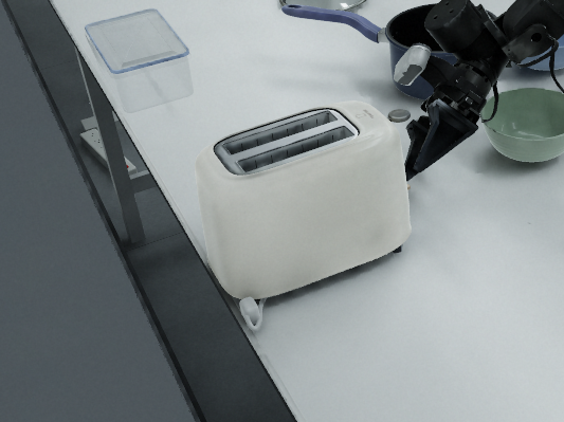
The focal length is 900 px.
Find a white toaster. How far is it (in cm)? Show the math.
Position in the image: (341, 173)
Edge pixels: (207, 252), (400, 144)
Size in the image = √((400 - 207)² + (252 - 144)²) = 221 px
Actual size ≈ 24.5 cm
Depth = focal length · actual size / size in the image = 900 · 24.5 / 221 = 99.8 cm
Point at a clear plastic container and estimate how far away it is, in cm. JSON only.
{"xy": [161, 54], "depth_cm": 136.9}
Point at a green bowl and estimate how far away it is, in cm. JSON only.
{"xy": [528, 134], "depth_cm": 123.8}
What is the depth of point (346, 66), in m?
1.458
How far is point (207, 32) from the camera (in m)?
1.604
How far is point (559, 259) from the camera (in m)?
1.035
